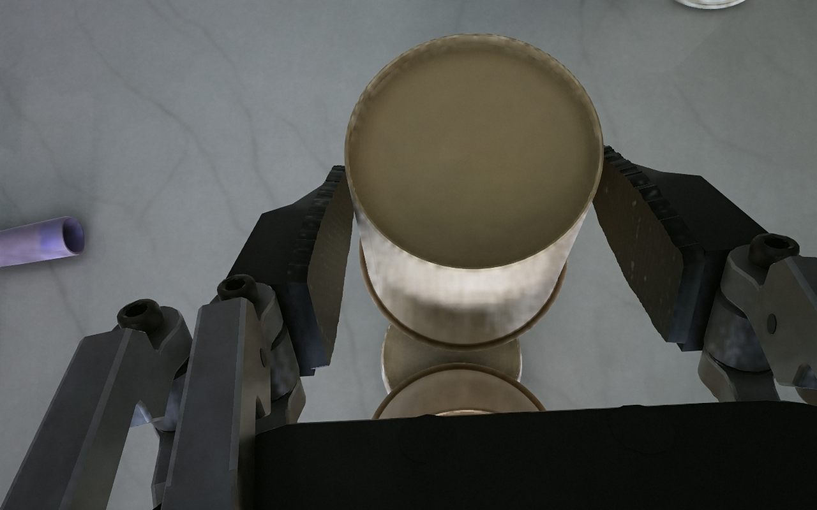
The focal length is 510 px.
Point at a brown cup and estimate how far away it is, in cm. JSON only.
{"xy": [497, 125], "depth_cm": 10.6}
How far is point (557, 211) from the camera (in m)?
0.10
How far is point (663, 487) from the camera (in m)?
0.04
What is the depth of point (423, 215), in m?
0.10
